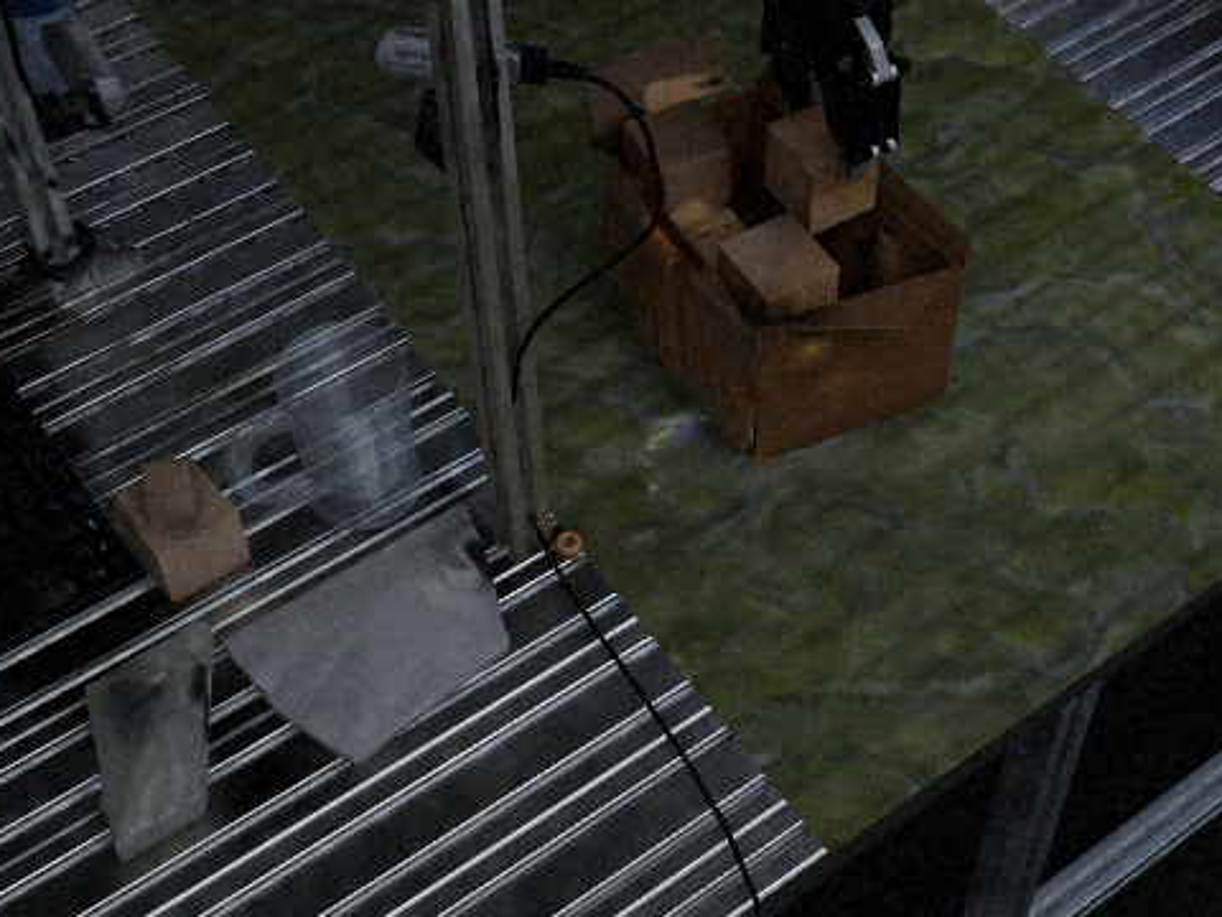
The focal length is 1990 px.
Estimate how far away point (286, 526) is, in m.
1.370
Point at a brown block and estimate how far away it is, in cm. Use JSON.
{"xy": [171, 523], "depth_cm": 129.2}
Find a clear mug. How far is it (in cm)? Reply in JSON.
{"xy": [350, 383], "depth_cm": 136.0}
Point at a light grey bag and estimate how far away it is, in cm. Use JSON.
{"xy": [337, 686], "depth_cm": 127.8}
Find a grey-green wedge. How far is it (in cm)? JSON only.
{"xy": [151, 790], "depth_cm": 121.4}
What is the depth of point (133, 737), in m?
1.228
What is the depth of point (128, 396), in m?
1.433
